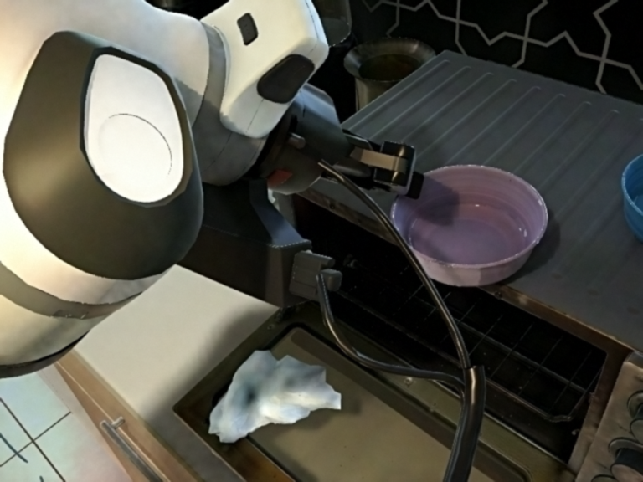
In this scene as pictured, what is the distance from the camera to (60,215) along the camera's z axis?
0.227 metres

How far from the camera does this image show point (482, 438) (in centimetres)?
57.5

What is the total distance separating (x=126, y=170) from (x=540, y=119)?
1.613 ft

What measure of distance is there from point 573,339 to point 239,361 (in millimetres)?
355

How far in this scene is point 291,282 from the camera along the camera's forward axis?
1.078 ft

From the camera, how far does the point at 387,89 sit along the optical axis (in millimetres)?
861

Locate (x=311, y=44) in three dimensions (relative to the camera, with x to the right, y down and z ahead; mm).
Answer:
(-5, -100, 314)

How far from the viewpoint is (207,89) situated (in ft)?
1.052

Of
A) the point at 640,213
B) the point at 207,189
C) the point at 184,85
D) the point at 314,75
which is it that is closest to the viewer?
the point at 184,85

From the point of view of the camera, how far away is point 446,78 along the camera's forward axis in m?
0.700

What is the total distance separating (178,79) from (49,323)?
0.133 metres

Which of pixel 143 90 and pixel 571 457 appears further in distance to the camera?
pixel 571 457

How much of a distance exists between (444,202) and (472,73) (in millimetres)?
248

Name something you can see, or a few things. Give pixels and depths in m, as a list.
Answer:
- oven rack (589, 387): 0.497 m
- crumpled cloth (264, 402): 0.599 m

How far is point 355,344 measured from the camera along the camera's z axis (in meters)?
0.667

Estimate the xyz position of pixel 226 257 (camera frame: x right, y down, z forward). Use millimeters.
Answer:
(-56, 10, 364)

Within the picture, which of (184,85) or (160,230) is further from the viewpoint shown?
(184,85)

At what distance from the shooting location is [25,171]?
226mm
